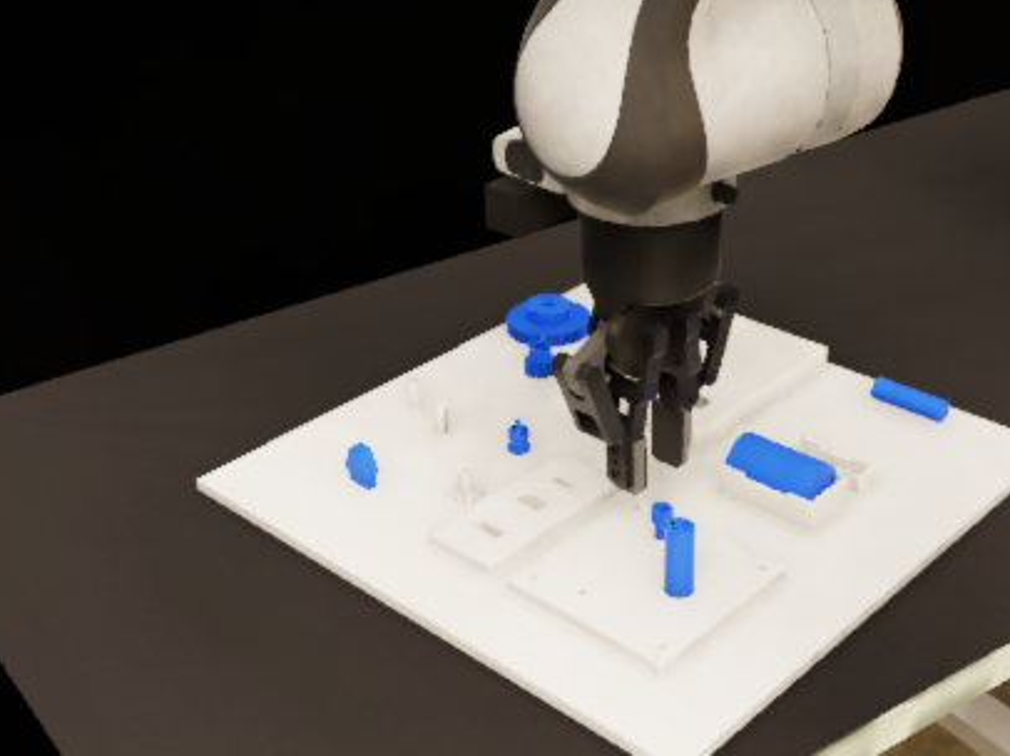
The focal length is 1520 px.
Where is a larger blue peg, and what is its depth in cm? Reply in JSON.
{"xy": [675, 563], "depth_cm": 81.1}
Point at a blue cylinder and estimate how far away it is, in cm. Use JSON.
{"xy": [896, 391], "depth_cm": 99.7}
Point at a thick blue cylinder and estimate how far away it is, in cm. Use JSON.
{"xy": [807, 471], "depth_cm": 88.2}
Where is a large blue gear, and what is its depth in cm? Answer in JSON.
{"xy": [528, 322], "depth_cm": 111.3}
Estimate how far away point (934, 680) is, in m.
0.776
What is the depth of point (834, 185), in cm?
137.1
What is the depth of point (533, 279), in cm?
121.8
